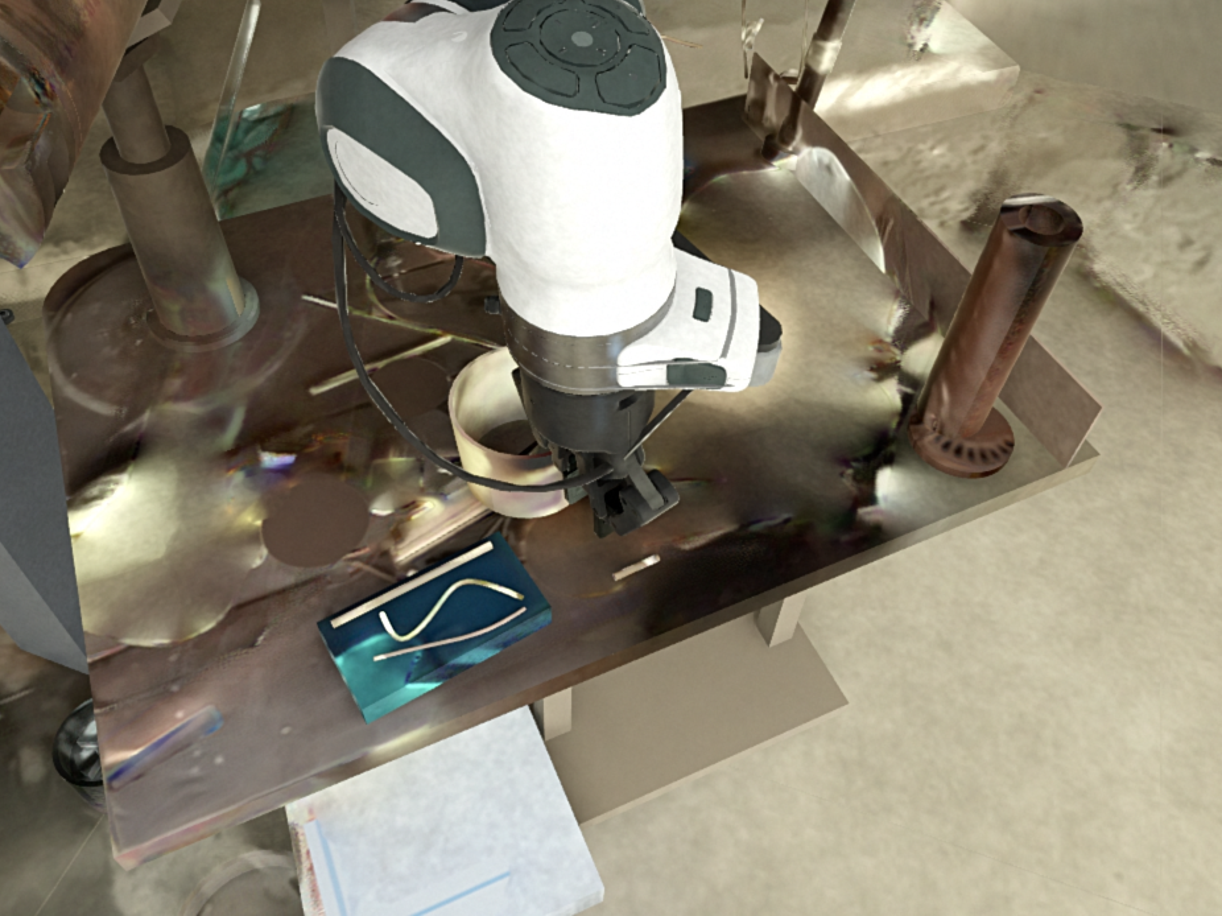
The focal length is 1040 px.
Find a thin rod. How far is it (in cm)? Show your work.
Pixel: (430, 574)
Edges: (332, 624), (490, 545)
Size in pixels = √((490 − 332)² + (624 − 545)²) = 177 px
True size ≈ 11.7 cm
Depth = focal length × true size ÷ size in pixels = 1040 × 11.7 ÷ 177 = 68.7 cm
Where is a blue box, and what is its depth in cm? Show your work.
Pixel: (415, 667)
Edges: (340, 674), (529, 575)
Size in pixels = √((529 − 340)² + (674 − 575)²) = 213 px
True size ≈ 13.8 cm
Depth = focal length × true size ÷ size in pixels = 1040 × 13.8 ÷ 213 = 67.4 cm
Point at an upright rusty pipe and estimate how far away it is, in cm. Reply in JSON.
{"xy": [981, 449], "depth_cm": 82.7}
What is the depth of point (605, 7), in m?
0.41
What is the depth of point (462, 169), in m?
0.44
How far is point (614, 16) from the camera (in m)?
0.41
